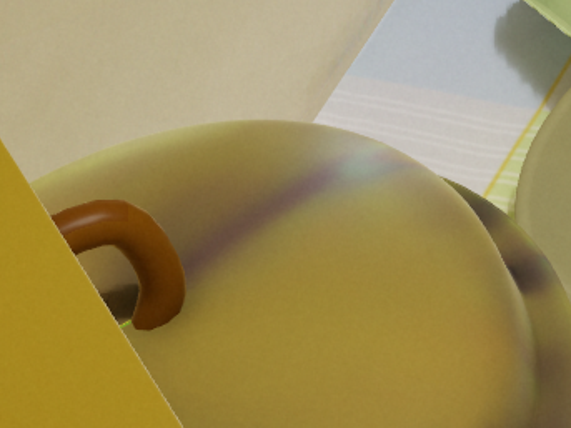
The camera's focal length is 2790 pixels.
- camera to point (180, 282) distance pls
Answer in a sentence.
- Point (180, 282) appears at a camera distance of 85.8 cm.
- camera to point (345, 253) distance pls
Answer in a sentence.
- Point (345, 253) appears at a camera distance of 86.4 cm.
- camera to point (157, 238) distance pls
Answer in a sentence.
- Point (157, 238) appears at a camera distance of 84.6 cm.
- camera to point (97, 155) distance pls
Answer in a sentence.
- Point (97, 155) appears at a camera distance of 95.9 cm.
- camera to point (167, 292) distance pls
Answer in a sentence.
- Point (167, 292) appears at a camera distance of 85.6 cm.
